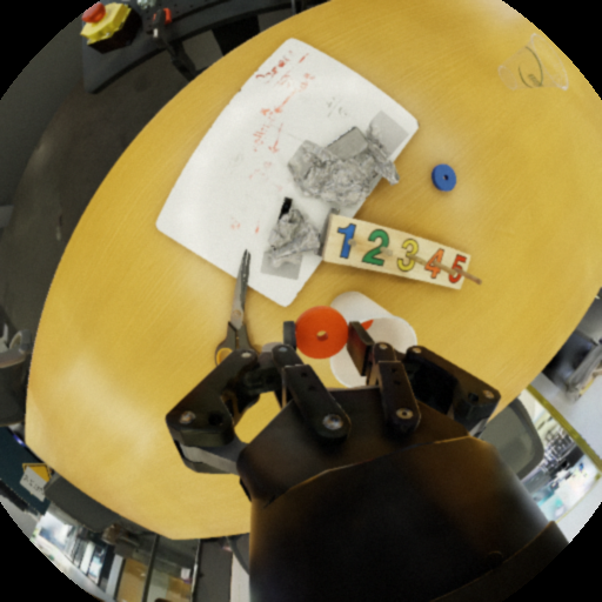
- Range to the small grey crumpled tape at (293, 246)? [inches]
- 10.7 inches
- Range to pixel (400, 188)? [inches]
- 10.7 inches
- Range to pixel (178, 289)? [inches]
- 11.9 inches
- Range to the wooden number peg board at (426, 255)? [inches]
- 11.2 inches
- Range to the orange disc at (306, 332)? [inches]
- 6.4 inches
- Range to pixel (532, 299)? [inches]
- 13.7 inches
